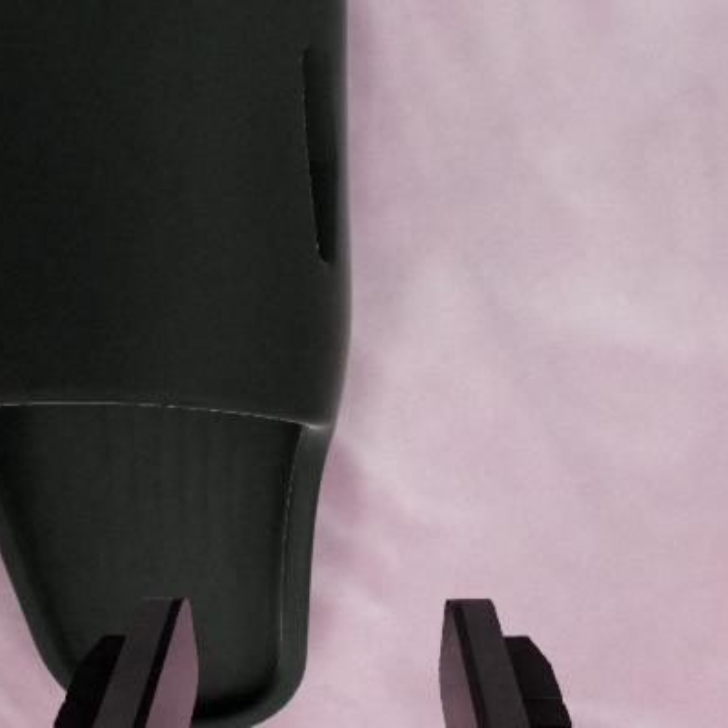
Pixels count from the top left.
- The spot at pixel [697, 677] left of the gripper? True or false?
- False.
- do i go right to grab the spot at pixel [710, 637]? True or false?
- True.
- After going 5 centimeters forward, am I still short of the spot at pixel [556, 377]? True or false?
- True.
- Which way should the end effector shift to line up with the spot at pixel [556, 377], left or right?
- Right.
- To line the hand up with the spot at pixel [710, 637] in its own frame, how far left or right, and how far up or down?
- Right by 13.0 centimeters, down by 9.5 centimeters.
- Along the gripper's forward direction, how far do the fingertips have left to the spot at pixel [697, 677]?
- Approximately 8.5 centimeters.
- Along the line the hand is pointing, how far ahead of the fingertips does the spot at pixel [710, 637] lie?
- Approximately 8.6 centimeters.
